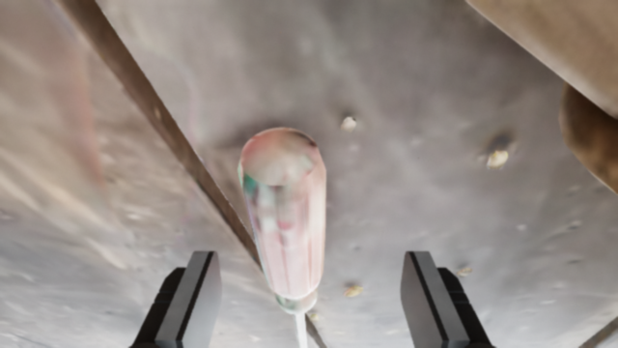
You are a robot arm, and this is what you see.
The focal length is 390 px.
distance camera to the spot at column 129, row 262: 6.9 inches
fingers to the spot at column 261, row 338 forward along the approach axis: 3.2 inches
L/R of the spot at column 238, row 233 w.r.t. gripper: Left
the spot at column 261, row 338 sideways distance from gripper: 1.3 inches to the left
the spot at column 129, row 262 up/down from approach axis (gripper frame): 1.0 inches down
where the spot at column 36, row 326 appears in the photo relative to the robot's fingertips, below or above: Below
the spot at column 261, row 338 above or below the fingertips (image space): Below
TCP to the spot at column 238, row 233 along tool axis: 1.3 inches
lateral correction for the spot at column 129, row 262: Left
